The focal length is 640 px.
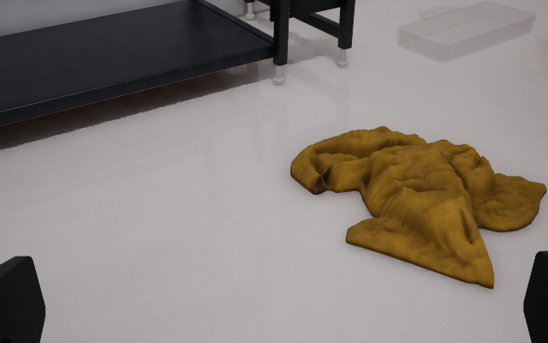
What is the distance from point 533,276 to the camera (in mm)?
116

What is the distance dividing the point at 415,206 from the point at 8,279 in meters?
0.301

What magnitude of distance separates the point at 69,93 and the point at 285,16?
0.609 ft

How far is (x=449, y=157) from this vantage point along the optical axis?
1.396ft

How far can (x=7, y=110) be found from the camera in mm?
456

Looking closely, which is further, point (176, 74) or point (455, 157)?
point (176, 74)

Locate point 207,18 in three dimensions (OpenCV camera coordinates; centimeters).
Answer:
(-6.4, -14.6, 61.6)

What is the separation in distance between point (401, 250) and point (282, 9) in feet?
0.830

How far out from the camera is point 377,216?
39.8 cm

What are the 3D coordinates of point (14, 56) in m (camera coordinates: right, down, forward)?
(-0.218, -0.097, 0.541)

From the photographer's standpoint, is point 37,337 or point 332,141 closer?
point 37,337

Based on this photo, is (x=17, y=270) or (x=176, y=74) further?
(x=176, y=74)

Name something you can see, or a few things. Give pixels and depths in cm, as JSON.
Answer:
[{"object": "clear shallow container", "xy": [463, 30], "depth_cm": 67.6}, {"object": "black metal shelf", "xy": [182, 51], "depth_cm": 54.6}, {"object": "mustard-brown cloth", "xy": [401, 197], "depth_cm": 38.3}]

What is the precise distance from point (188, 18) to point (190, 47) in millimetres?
77

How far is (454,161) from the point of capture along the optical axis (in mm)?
411

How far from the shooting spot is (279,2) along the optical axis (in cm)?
52.8

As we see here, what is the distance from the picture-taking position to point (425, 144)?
1.426 ft

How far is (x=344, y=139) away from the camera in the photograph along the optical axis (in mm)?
450
